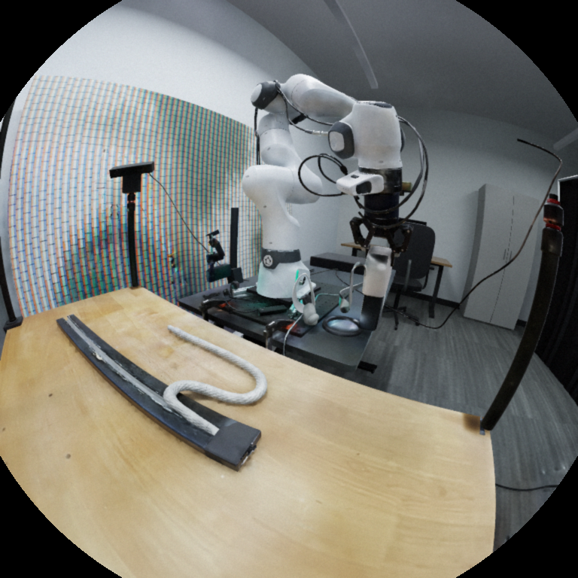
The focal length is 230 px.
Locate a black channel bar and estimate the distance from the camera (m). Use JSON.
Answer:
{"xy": [235, 434], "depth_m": 0.257}

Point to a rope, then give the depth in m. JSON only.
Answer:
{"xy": [260, 388], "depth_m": 0.351}

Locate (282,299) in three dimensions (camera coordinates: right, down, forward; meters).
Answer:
(-0.018, 0.031, 0.661)

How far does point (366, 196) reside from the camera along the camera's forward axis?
1.345ft

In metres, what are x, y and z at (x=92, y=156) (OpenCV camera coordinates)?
(-0.940, -0.631, 0.678)

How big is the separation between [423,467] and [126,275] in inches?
52.85

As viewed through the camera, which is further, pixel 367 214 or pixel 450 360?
pixel 450 360

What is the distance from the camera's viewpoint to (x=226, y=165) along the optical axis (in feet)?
4.789

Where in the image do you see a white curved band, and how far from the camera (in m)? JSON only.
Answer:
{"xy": [308, 299], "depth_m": 0.583}

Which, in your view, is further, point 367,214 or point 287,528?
point 367,214

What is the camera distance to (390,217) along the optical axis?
0.405 m

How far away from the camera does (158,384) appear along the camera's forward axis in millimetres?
325

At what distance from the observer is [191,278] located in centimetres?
139.6

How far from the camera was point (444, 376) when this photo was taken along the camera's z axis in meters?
1.445

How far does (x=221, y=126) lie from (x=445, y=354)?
268.4cm

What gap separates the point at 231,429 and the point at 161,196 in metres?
1.271

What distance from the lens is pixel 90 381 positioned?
0.295 meters

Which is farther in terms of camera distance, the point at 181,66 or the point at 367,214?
the point at 181,66

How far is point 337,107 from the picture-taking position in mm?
462

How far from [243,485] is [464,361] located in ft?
7.350
